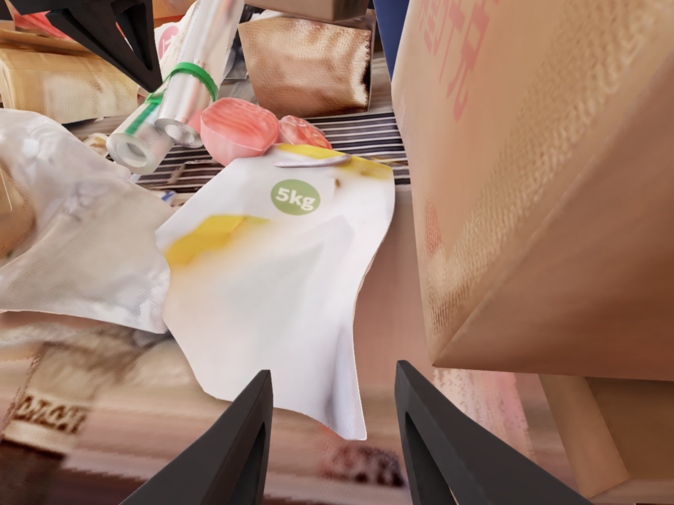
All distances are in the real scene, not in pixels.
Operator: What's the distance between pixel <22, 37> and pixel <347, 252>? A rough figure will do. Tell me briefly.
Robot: That's roughly 0.59 m.
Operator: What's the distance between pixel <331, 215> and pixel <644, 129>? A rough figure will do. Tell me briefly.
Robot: That's roughly 0.30 m.
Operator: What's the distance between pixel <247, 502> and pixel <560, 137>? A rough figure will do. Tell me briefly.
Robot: That's roughly 0.11 m.
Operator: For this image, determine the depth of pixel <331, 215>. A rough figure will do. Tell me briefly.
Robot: 0.36 m, roughly.
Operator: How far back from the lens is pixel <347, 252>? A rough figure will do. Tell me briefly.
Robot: Its depth is about 0.27 m.
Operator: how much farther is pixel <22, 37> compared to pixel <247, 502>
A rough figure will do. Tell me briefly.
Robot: By about 0.41 m.
